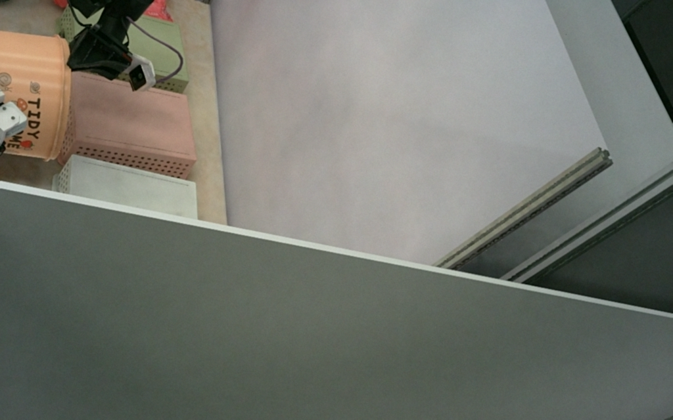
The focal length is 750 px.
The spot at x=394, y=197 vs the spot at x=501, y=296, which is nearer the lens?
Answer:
The spot at x=501, y=296.
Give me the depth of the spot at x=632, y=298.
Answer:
1.38 m.
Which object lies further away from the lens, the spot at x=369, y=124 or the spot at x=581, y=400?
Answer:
The spot at x=369, y=124.
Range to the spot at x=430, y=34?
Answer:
1.25 m.
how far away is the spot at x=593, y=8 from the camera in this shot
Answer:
1.22 m.
